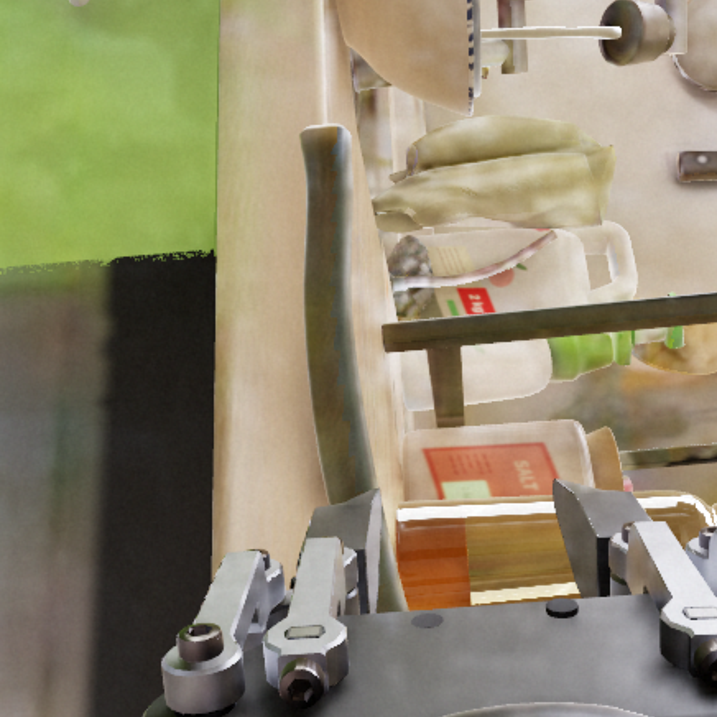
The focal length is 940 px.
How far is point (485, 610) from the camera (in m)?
0.141
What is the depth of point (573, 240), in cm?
88.2
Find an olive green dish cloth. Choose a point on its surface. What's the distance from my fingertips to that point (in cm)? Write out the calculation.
Where the fingertips would meet: at (467, 494), depth ~ 23.4 cm
Olive green dish cloth: at (515, 178), depth ~ 79.5 cm
Ahead = object depth - fingertip depth = 79.5 - 23.4 = 56.1 cm
Right of the fingertips ~ 6.9 cm
Down from the fingertips ~ -21.2 cm
Distance = sqrt(ahead**2 + right**2 + down**2) = sqrt(56.1**2 + 6.9**2 + (-21.2)**2) = 60.4 cm
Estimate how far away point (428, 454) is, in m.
0.653
